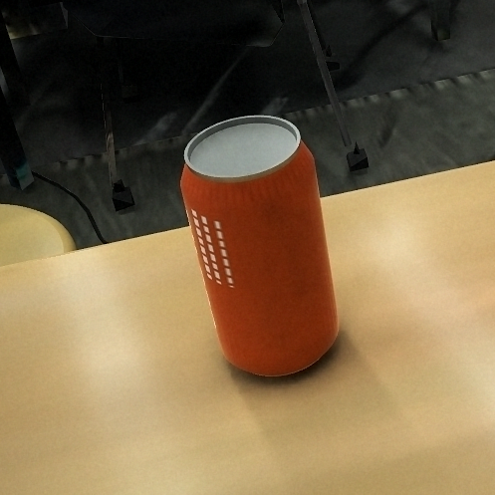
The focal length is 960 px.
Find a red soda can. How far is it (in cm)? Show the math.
Pixel: (288, 302)
Edges: (238, 117), (278, 376)
Size in the image = √((278 − 238)² + (376 − 117)²) = 262 px
Physical size ≈ 13.3 cm
Distance = focal length × physical size ÷ size in the image = 960 × 13.3 ÷ 262 = 48.7 cm
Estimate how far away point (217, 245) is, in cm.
45.0
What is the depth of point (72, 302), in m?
0.570
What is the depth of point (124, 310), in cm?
55.9
